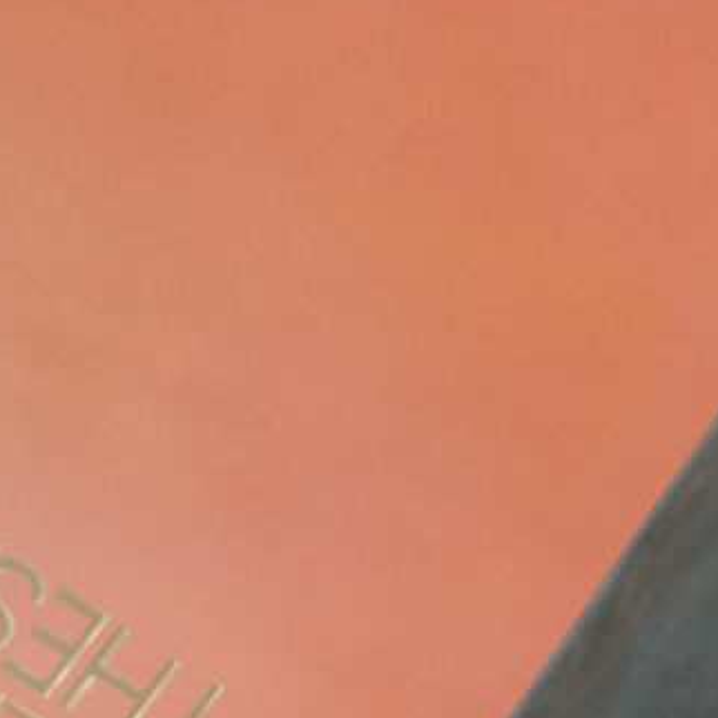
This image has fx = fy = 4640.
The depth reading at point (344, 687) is 476 millimetres.
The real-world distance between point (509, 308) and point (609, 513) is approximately 28 millimetres.
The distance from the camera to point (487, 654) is 482 millimetres.
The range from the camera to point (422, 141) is 518 millimetres.
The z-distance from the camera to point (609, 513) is 494 millimetres.
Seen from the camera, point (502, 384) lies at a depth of 501 millimetres.
